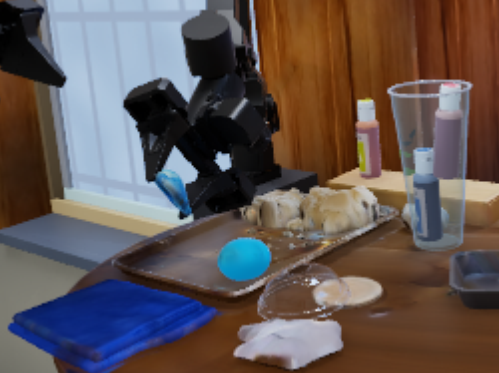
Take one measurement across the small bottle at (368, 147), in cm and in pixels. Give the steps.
Physical size ≈ 7.8 cm
Opposite edges: (367, 122), (371, 179)
Size in pixels = √((371 - 367)² + (179 - 122)²) = 57 px
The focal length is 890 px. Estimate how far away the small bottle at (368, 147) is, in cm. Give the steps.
Depth = focal length · physical size / size in pixels = 890 · 7.8 / 57 = 121.8 cm
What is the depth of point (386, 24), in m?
1.31
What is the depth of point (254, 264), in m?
0.92
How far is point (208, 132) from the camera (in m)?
1.01
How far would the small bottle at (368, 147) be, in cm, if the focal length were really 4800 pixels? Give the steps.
Depth = focal length · physical size / size in pixels = 4800 · 7.8 / 57 = 656.8 cm
